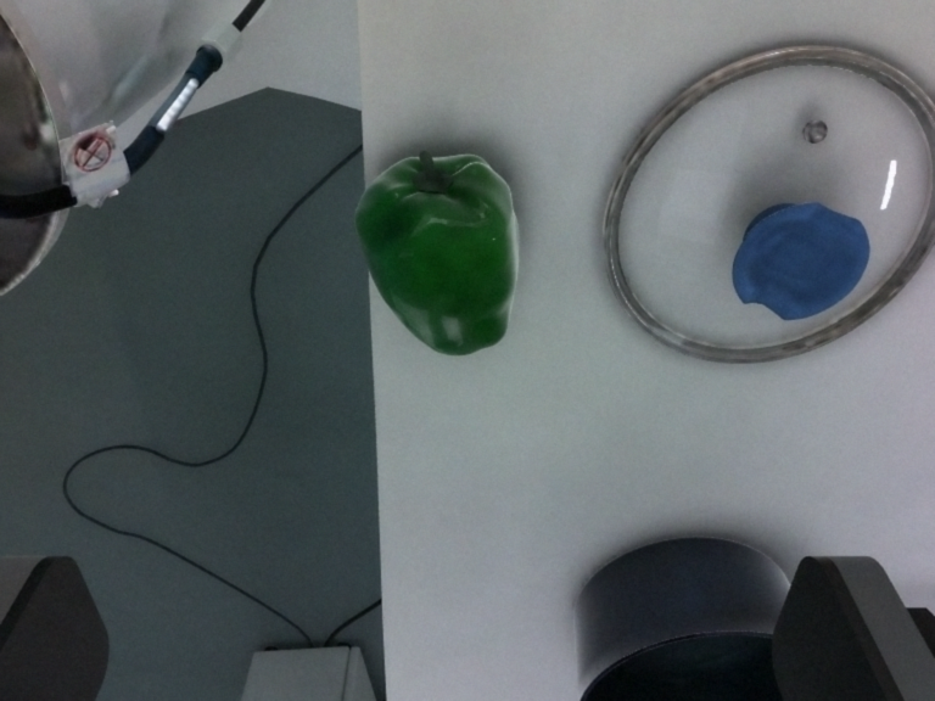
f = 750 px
Prompt: Does the clear glass pot lid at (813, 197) lie on the left-hand or right-hand side of the gripper? Return JSON.
Response: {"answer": "right"}

Prompt: Does the extended centerline of the gripper come within 3.5 cm of the point at (561, 121)? Return JSON.
Response: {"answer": false}

Prompt: Say how far the tool tip is from the green bell pepper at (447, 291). Answer in centimeters. Return JSON.
Response: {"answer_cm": 24.1}

Prompt: Tell me the sideways offset of the point at (791, 447) relative to the end effector. Answer in centimeters. Return JSON. Positive means right.
Response: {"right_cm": 20.8}

